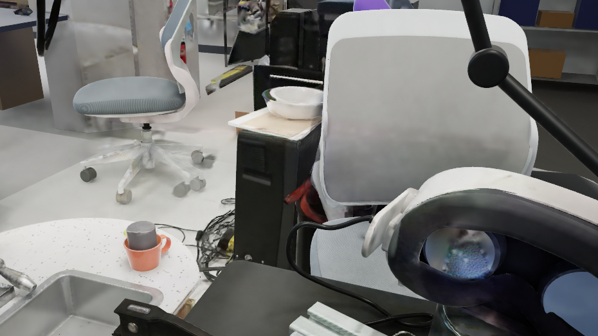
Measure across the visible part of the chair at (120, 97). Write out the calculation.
Actual size ~ 54.6 cm
Edges: (73, 99), (199, 95)
Apparent size = sqrt((199 - 73)**2 + (99 - 95)**2) = 126 px
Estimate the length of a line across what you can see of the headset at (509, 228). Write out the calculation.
Actual size ~ 10.8 cm
Edges: (471, 315), (533, 177)
Apparent size = sqrt((533 - 471)**2 + (315 - 177)**2) = 151 px
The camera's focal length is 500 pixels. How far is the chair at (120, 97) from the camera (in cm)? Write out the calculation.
Distance = focal length * actual size / apparent size = 500 * 54.6 / 126 = 216.7 cm
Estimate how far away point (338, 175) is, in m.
1.13
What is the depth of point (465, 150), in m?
1.12
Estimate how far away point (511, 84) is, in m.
0.49
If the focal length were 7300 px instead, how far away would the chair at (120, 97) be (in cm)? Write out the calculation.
Distance = focal length * actual size / apparent size = 7300 * 54.6 / 126 = 3163.3 cm
